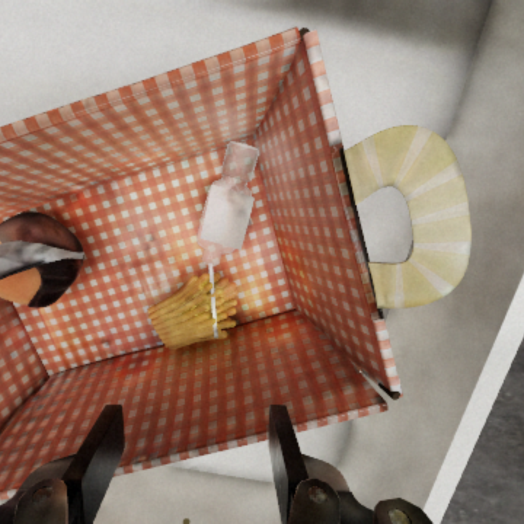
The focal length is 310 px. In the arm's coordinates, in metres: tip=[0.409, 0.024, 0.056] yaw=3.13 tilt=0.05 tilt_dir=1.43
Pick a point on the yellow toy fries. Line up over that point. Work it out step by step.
Yellow toy fries: pixel (176, 325)
Where the gripper would land: (209, 325)
Gap right in the image ≈ -0.024 m
Gap up in the image ≈ 0.001 m
Image right, in the arm's axes = (cos(yaw), sin(yaw)) = (cos(3.13), sin(3.13)) = (-1.000, 0.012)
Image up, in the arm's axes = (-sin(yaw), cos(yaw)) = (-0.012, -1.000)
Move = gap right · image right + gap up · image up = -0.024 · (-1.000, 0.012) + 0.001 · (-0.012, -1.000) = (0.024, -0.001) m
Target = tip + move = (0.409, 0.024) + (0.024, -0.001) = (0.433, 0.023) m
Distance to move = √(0.024² + (-0.001)²) = 0.024 m
Already lined up (within 0.02 m)? 0.024 ≥ 0.02, so no
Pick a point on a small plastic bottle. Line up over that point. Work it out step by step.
Small plastic bottle: pixel (220, 213)
Where the gripper would land: (209, 325)
Gap right in the image ≈ 0.008 m
Gap up in the image ≈ 0.081 m
Image right, in the arm's axes = (cos(yaw), sin(yaw)) = (cos(3.13), sin(3.13)) = (-1.000, 0.012)
Image up, in the arm's axes = (-sin(yaw), cos(yaw)) = (-0.012, -1.000)
Move = gap right · image right + gap up · image up = 0.008 · (-1.000, 0.012) + 0.081 · (-0.012, -1.000) = (-0.009, -0.081) m
Target = tip + move = (0.409, 0.024) + (-0.009, -0.081) = (0.400, -0.057) m
Distance to move = √((-0.009)² + (-0.081)²) = 0.081 m
Already lined up (within 0.02 m)? 0.081 ≥ 0.02, so no
